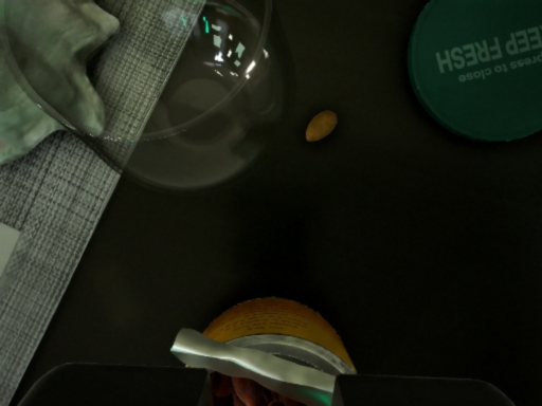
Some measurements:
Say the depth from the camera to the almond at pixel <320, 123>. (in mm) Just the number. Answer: 203
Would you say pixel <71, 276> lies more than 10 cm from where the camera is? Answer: Yes.
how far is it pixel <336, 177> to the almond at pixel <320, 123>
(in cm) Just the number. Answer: 3.0
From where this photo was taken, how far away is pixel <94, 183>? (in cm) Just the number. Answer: 21.2
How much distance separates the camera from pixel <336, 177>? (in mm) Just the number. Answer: 212
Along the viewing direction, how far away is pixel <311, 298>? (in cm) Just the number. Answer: 21.2
